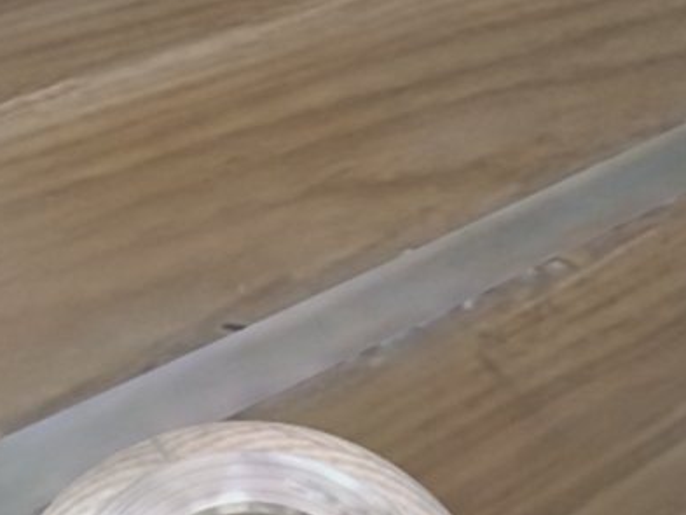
**What's the camera's distance to the spot at [199, 418]? Answer in centimeters.**
24.1 centimeters

**Tell me the distance from the camera to the spot at [154, 81]. Answer in centimeters.**
30.9 centimeters

**How far apart, point to point, are the spot at [234, 20] and the spot at [154, 81]? Answer in centimeters.**
3.3 centimeters

**The spot at [339, 271] — depth? Answer in centimeters.**
27.2 centimeters

**Which lies at a shorter distance from the camera: the spot at [84, 379] or the spot at [425, 503]?**
The spot at [425, 503]

**Guess how far the spot at [234, 20] is from the lens. Answer in centimeters.**
32.9 centimeters

**Depth reading at the spot at [123, 74]? Answer in centimeters.**
31.0 centimeters

